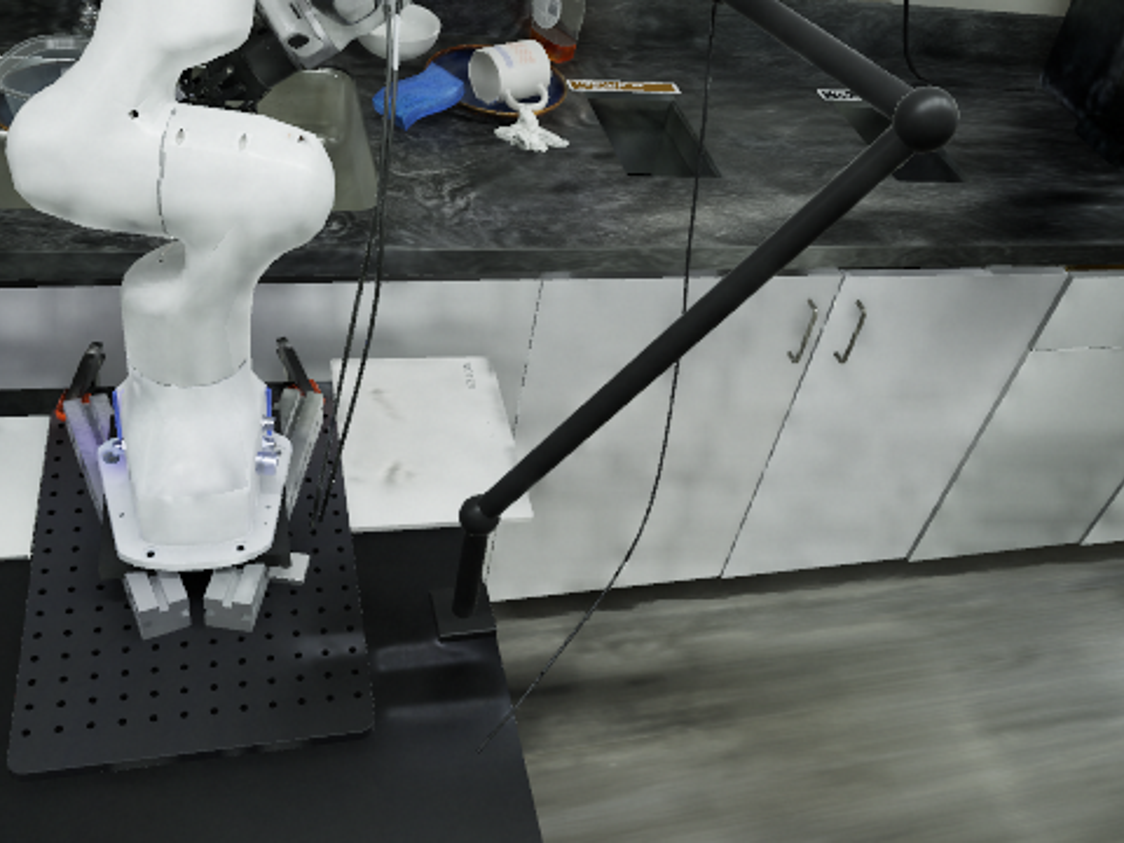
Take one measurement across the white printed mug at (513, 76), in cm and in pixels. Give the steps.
Actual size: about 12.2 cm
Edges: (468, 76), (549, 76)
Size in the image = 549 - 468 = 81 px
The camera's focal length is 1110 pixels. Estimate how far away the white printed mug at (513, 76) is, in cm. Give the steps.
Depth = focal length * actual size / size in the image = 1110 * 12.2 / 81 = 167.2 cm
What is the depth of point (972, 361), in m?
1.844
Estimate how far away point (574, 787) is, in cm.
184.1
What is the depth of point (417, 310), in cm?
145.9
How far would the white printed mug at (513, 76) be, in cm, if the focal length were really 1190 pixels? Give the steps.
Depth = focal length * actual size / size in the image = 1190 * 12.2 / 81 = 179.2 cm
